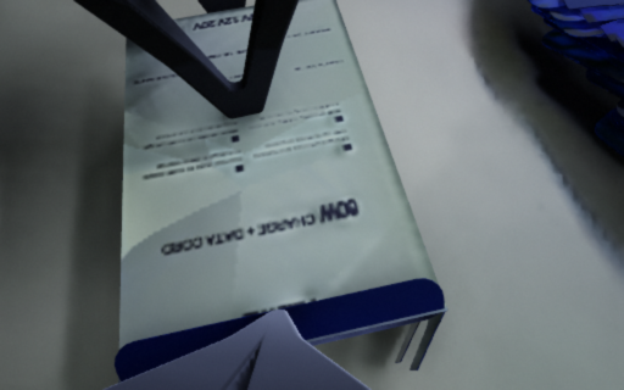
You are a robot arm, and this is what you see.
What planar nudge makes the fingers point straight at the point at (216, 38)? Roughly is fine. Reply in plain English.
Answer: Approximately 3 cm to the left and 9 cm up.
What planar nudge makes the fingers point straight at the point at (383, 245)? Roughly is fine. Reply in plain English.
Answer: Approximately 3 cm to the right and 2 cm up.
What planar nudge makes the fingers point straight at the point at (377, 274)? Roughly is fine. Reply in plain English.
Answer: Approximately 3 cm to the right and 1 cm up.
Find the distance between the point at (383, 245) and the camera. Roughly is fine. Reply in plain English.
Answer: Maybe 12 cm.
How far ahead of your fingertips is the point at (216, 38), counting only the way the gripper faces? Roughly is fine. Reply in plain English.
Answer: Estimated 8 cm.
